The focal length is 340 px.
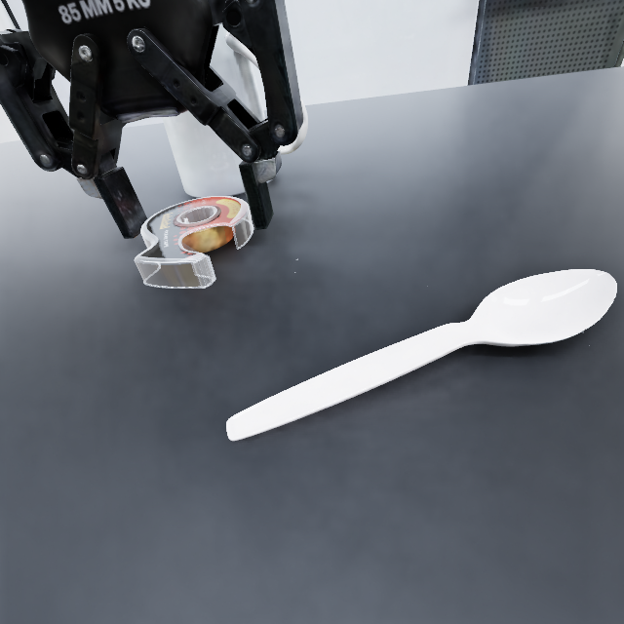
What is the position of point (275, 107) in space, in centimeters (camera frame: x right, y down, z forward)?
(-1.7, -9.3, 15.6)

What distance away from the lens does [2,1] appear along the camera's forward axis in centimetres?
90.6

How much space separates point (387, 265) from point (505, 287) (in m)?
0.056

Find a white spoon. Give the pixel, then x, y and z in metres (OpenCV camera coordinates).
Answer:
[564, 318], at (0.093, 0.002, 0.126)

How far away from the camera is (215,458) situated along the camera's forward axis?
0.106 meters

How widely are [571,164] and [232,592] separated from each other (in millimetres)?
311

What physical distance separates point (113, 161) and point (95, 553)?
19.5 cm

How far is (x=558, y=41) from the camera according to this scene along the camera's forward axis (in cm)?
75.7

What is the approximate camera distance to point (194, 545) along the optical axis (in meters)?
0.088

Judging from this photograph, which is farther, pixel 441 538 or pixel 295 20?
pixel 295 20

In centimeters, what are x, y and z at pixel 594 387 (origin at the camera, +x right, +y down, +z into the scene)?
(8.9, 2.4, 10.8)

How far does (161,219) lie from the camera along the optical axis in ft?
0.721

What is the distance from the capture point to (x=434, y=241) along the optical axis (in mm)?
187

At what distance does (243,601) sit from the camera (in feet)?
0.257

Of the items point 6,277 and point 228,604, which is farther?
point 6,277

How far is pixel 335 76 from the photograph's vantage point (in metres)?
0.876

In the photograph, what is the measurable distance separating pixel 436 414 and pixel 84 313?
0.174 metres

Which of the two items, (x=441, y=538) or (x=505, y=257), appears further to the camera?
(x=505, y=257)
